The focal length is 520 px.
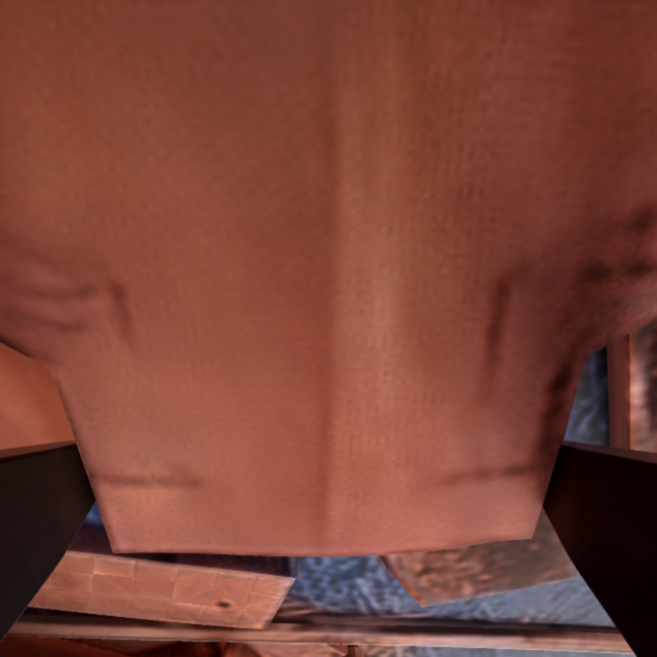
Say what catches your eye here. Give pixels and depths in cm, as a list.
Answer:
- thin wooden stick (78, 626): 17.4 cm

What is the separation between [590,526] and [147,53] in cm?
8.3

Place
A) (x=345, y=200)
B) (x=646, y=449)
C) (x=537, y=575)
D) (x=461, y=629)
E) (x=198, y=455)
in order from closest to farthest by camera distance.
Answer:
1. (x=345, y=200)
2. (x=198, y=455)
3. (x=646, y=449)
4. (x=537, y=575)
5. (x=461, y=629)

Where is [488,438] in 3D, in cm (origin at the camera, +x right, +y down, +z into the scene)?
(2.5, 1.7, 8.2)

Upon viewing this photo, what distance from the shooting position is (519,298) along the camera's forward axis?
0.070 meters

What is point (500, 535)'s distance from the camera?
0.093 meters

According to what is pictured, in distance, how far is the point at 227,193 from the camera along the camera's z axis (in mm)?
63

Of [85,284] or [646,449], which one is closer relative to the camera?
[85,284]

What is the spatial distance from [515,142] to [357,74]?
0.065 ft

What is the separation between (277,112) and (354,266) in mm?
21

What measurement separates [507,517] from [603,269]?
0.153ft

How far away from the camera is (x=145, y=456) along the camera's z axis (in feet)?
0.276

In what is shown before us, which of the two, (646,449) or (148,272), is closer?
(148,272)

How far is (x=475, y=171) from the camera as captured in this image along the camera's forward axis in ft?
0.204

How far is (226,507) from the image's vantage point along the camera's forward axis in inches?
3.49

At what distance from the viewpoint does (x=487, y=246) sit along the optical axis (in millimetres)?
67

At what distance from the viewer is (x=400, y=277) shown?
68mm

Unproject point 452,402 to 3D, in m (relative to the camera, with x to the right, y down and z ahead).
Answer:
(0.018, 0.011, 0.078)
